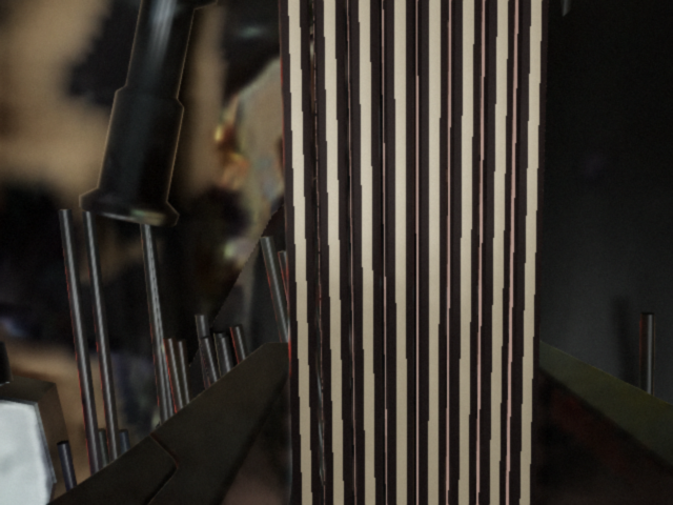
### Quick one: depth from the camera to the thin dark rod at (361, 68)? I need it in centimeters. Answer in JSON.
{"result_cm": 8.4}

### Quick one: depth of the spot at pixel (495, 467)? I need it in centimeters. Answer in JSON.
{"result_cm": 9.3}

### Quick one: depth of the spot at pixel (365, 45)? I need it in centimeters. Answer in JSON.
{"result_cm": 8.4}

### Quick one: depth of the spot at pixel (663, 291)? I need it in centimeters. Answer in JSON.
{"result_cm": 18.8}

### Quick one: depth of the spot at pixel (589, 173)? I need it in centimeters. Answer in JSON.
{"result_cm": 19.1}

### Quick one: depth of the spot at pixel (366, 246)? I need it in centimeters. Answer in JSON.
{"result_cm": 8.7}

